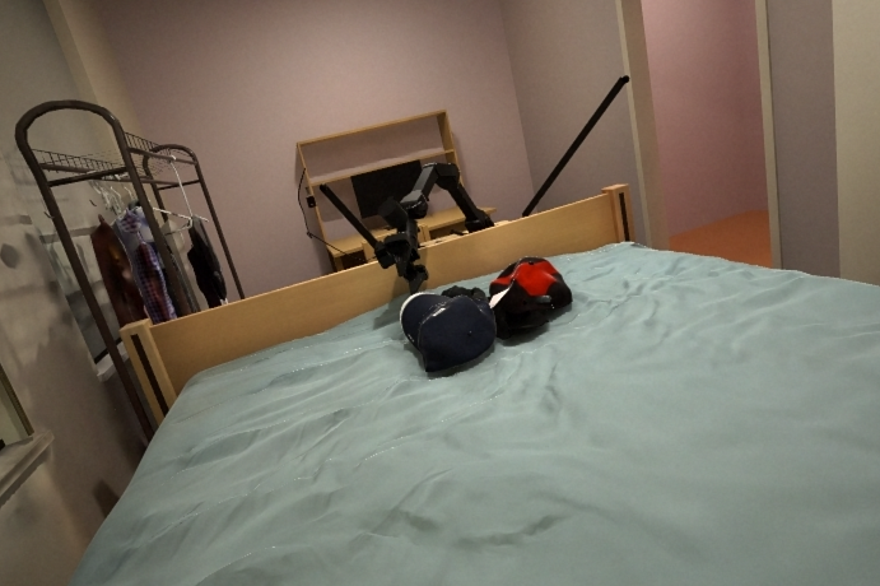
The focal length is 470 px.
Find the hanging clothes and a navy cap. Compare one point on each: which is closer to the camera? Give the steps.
Hanging clothes: pixel (148, 280), depth ≈ 163.2 cm
Navy cap: pixel (455, 331), depth ≈ 100.8 cm
Depths: 100.8 < 163.2
Closer to the camera: navy cap
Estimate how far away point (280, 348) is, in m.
1.318
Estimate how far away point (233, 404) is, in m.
1.021
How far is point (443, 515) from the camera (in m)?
0.580
